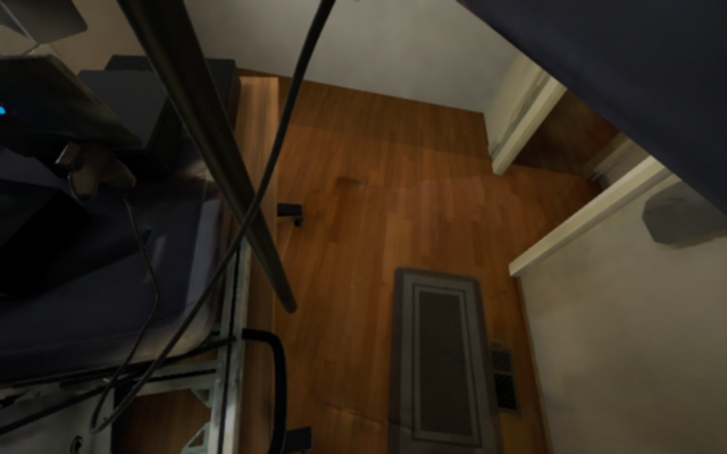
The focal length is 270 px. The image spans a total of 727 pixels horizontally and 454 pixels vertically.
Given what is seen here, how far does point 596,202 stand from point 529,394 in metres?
0.96

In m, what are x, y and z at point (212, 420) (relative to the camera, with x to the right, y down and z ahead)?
(-0.245, 0.316, 0.443)

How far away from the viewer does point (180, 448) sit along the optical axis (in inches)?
17.67

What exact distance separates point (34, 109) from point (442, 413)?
155.2 centimetres

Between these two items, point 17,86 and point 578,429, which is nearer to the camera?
point 17,86

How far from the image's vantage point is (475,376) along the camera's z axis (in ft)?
4.39

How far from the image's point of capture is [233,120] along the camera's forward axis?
33.26 inches

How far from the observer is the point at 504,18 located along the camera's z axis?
57 mm

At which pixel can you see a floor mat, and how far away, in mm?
(448, 334), 1433 mm

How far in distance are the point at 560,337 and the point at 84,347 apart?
1.62 meters

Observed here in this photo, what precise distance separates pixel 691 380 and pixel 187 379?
129.9 centimetres

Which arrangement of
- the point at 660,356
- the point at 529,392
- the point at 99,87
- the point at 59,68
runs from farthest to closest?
1. the point at 529,392
2. the point at 660,356
3. the point at 99,87
4. the point at 59,68

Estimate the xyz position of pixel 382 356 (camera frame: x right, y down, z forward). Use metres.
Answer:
(0.093, 0.645, 1.347)

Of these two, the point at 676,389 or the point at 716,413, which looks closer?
the point at 716,413

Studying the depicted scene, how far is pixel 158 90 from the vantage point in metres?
0.54

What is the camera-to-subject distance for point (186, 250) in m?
0.44

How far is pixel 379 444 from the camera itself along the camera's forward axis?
1.16m

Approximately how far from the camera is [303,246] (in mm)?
1629
